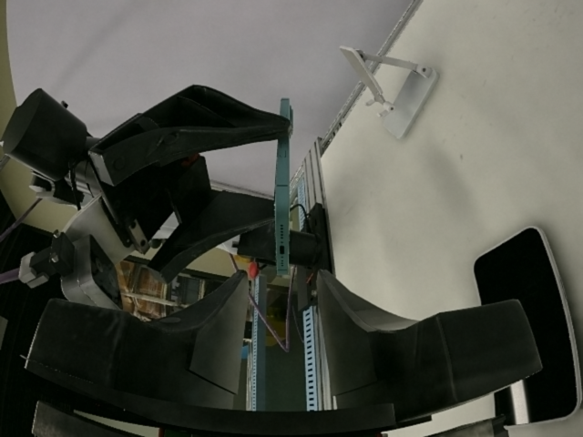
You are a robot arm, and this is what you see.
Between the white phone stand at 424,75 and the phone at 283,265, the end-of-arm tool is nearest to the phone.
Out of the surface at 41,157 and the surface at 548,152, the TCP is closer to the surface at 41,157.
The camera sees the surface at 565,84 at a depth of 13 cm.
With respect to the fingers, the surface at 565,84 is located on the right.
